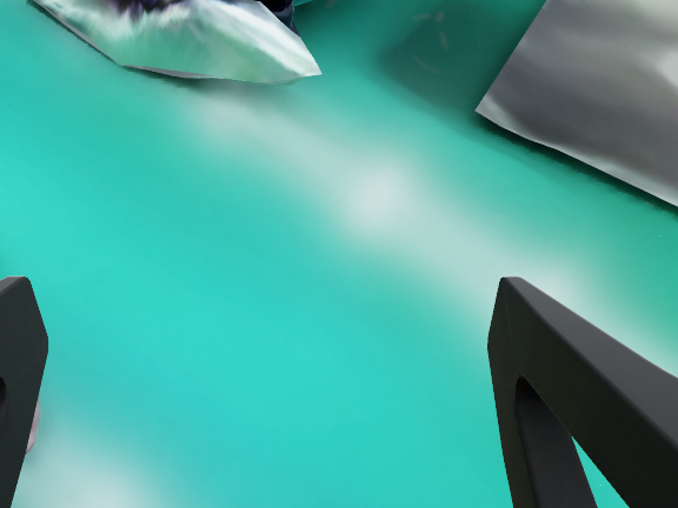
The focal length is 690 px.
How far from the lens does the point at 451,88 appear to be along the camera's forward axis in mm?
380

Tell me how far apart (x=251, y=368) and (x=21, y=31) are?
193 mm

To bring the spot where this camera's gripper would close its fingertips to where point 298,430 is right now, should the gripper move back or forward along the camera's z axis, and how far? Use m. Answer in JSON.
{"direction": "forward", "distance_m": 0.138}

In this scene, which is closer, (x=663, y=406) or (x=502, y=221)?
(x=663, y=406)

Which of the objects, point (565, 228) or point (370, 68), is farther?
point (370, 68)

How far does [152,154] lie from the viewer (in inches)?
11.48

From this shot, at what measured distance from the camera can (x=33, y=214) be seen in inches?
10.15

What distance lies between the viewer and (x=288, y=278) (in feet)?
0.91

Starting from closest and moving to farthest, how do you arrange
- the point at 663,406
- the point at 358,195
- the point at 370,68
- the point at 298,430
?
the point at 663,406 < the point at 298,430 < the point at 358,195 < the point at 370,68

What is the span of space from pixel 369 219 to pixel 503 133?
0.11 metres

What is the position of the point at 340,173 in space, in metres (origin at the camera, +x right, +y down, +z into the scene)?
(0.001, -0.037, 0.318)

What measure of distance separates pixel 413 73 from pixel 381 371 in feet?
0.61

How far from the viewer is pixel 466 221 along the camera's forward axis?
32.5 cm

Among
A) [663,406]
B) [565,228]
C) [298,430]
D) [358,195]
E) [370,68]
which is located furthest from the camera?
[370,68]

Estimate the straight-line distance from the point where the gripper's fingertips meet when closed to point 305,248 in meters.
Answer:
0.18

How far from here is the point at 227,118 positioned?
0.32m

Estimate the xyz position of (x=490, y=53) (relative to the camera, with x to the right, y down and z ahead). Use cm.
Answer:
(9.0, -11.9, 41.1)

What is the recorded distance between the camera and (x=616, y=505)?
0.26m

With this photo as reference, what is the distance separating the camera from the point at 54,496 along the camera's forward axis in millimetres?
205

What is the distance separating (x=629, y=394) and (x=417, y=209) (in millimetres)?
258

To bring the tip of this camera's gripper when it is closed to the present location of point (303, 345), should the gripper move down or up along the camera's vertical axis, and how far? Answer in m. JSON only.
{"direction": "down", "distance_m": 0.026}

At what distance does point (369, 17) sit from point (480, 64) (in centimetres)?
7.0

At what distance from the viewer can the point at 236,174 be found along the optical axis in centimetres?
29.9

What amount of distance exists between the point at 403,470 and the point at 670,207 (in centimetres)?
22.9

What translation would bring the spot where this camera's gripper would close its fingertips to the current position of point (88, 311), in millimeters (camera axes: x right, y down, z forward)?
(-79, 12, 140)

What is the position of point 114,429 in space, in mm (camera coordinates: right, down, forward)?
(-73, 58, 222)

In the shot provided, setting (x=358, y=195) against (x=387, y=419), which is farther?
(x=358, y=195)
